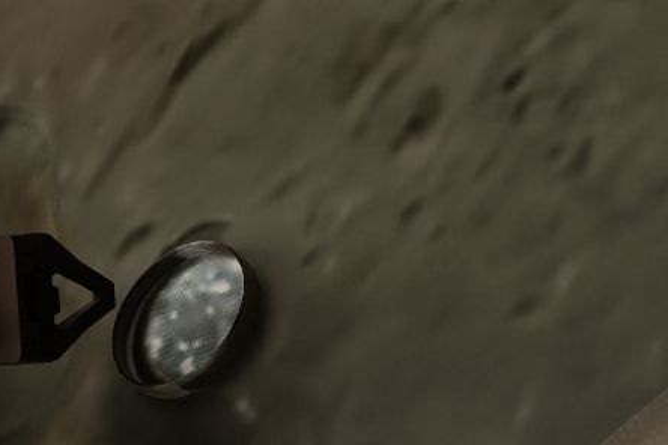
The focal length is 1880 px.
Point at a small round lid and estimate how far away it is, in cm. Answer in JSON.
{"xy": [202, 329], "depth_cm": 103.6}
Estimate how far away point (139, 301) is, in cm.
107.7
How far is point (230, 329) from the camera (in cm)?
100.6
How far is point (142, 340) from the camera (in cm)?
106.0
